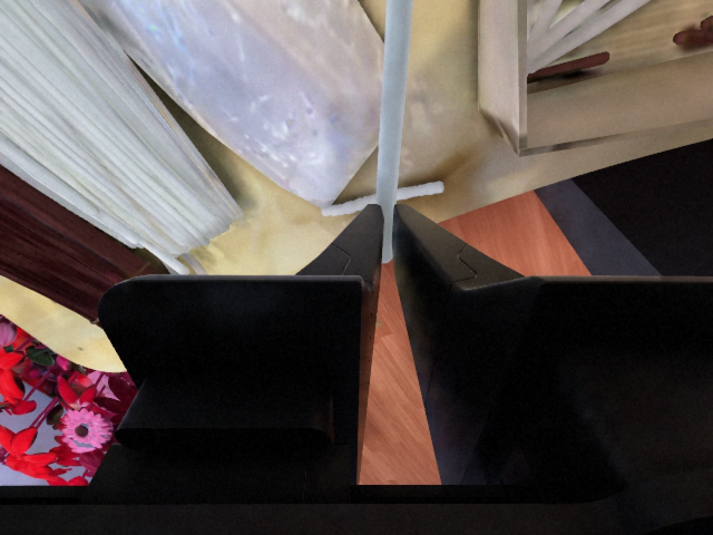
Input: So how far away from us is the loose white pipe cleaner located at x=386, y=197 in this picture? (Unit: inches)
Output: around 4.0 in
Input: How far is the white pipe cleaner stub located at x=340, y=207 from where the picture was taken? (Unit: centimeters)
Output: around 21.3 cm
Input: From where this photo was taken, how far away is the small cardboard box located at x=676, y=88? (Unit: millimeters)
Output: around 141 mm
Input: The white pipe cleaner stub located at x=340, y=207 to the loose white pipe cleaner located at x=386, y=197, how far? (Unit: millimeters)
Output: around 114 mm
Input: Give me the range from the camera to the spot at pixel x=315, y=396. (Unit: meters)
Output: around 0.043 m
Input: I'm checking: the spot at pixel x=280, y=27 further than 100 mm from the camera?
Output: yes
